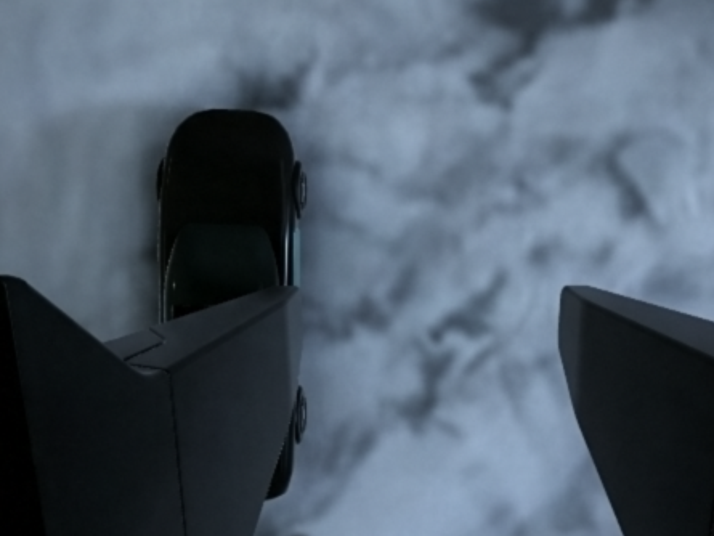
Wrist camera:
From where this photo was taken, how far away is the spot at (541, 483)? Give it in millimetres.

148

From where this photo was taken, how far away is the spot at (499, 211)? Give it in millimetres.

144

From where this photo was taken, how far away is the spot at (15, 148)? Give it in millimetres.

150

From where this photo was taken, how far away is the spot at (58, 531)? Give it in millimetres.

52

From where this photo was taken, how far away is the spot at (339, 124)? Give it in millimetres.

145

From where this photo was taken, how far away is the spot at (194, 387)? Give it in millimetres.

74

